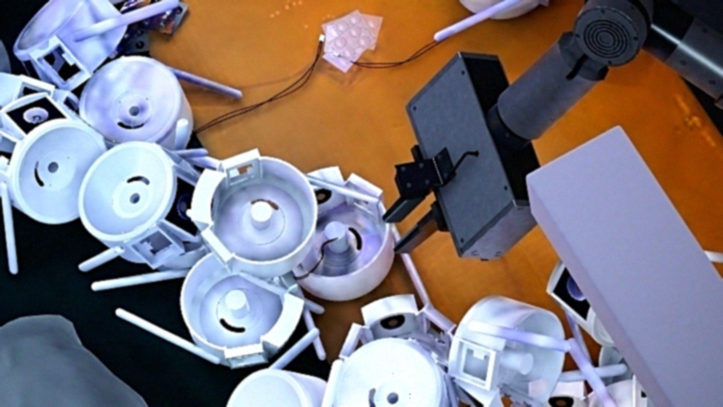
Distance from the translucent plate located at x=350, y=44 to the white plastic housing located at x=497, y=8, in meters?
The distance is about 0.14 m.

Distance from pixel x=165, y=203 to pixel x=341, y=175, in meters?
The distance is about 0.17 m.

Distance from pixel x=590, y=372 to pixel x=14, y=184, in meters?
The distance is about 0.54 m.

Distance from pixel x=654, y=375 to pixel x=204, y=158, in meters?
The distance is about 1.38 m.

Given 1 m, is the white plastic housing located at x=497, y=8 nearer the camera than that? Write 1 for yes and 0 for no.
0

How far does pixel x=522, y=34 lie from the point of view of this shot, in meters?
Approximately 2.66 m.

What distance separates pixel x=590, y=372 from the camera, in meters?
The camera is 2.40 m from pixel x=590, y=372.

